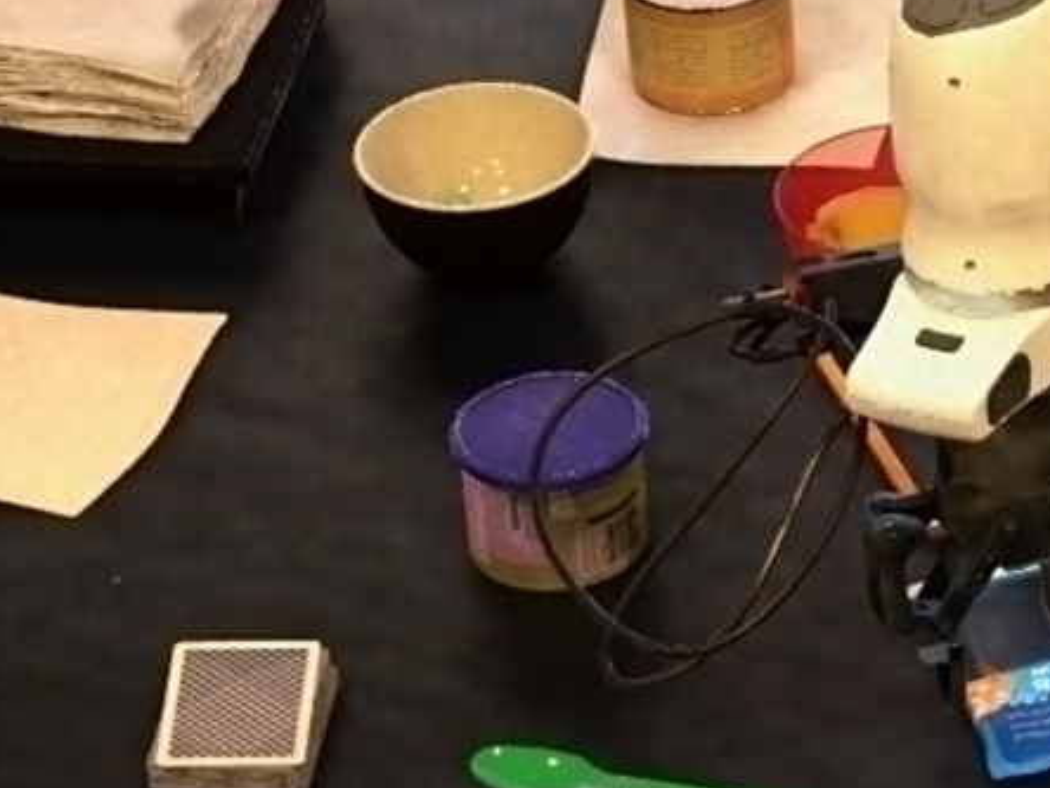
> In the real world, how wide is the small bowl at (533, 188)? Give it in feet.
0.4 ft
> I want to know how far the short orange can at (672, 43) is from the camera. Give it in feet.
11.1 ft
